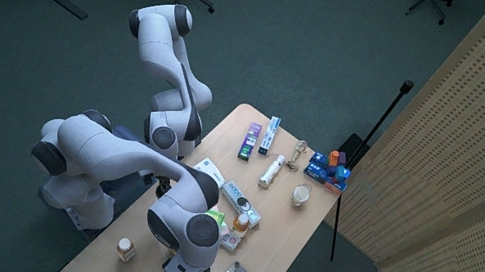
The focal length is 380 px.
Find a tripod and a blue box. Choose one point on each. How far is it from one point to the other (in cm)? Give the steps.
Tripod: pixel (406, 86), depth ≈ 143.0 cm
Blue box: pixel (315, 168), depth ≈ 185.4 cm
Difference in the image plane ≈ 40.7 cm
Depth difference = 185.4 - 143.0 = 42.4 cm
Distance = √(difference in the image plane² + depth difference²) = √(40.7² + 42.4²) = 58.8 cm
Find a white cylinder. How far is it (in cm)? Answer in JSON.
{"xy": [276, 164], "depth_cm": 183.6}
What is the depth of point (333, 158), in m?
1.811
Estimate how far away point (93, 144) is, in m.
0.876
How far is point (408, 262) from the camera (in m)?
2.186
